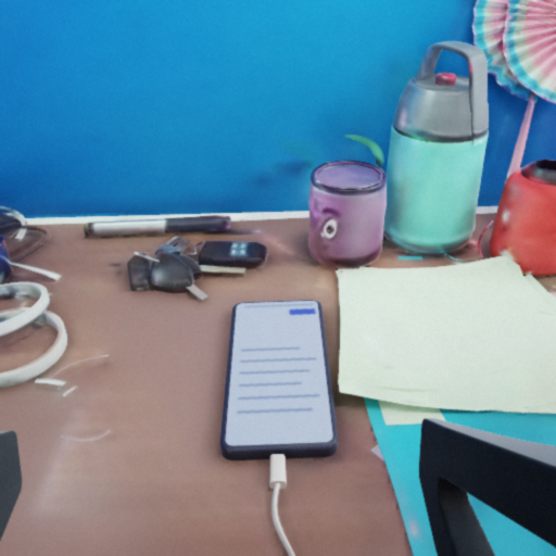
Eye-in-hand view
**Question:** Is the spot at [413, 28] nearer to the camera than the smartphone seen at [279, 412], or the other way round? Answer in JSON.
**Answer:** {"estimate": "smartphone seen at [279, 412]"}

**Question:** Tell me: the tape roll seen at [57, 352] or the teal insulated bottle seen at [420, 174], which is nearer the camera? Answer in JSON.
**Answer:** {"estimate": "tape roll"}

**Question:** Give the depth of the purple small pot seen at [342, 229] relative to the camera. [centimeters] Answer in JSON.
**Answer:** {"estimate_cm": 53.6}

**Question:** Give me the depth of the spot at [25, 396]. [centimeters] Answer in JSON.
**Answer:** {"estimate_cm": 43.0}

